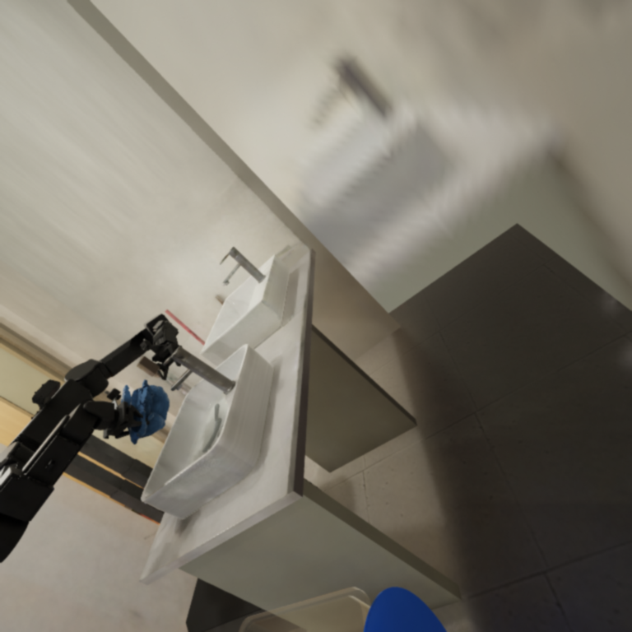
Straight-line distance, the blue cloth near x=157, y=406 to the sink tap near x=248, y=265 (cm)? Digits only.
77.4
Find the distance between the white sink basin near x=183, y=492 and the camera. Answer in cm. Digits only.
104.5
Tell me the distance between the camera and the spot at pixel x=216, y=374. Answer in cm. Digits only.
113.6
the blue cloth near x=157, y=406 or the sink tap near x=248, y=265 nearer to camera
blue cloth
I'm trying to figure out if the spot at pixel x=419, y=615 or the spot at pixel x=234, y=616 is closer to the camera. Which?
spot at pixel x=419, y=615
Distance of the spot at pixel x=64, y=457 from the lens (cm)? Digits only.
93.4
